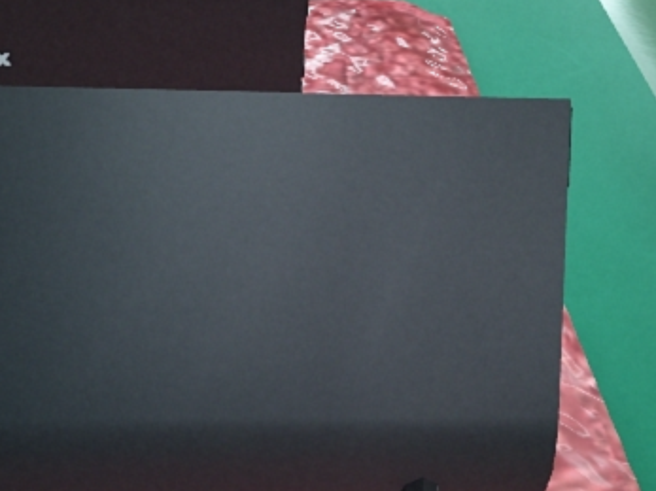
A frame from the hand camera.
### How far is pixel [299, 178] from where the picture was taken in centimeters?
15.6 centimetres

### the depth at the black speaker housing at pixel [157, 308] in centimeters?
15.4 centimetres

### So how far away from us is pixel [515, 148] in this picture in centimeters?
15.9 centimetres

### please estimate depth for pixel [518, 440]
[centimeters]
16.2 centimetres

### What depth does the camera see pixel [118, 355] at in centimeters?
15.4 centimetres

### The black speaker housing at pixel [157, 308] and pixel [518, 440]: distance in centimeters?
5.3 centimetres

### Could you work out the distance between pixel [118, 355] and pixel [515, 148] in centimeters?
6.1 centimetres

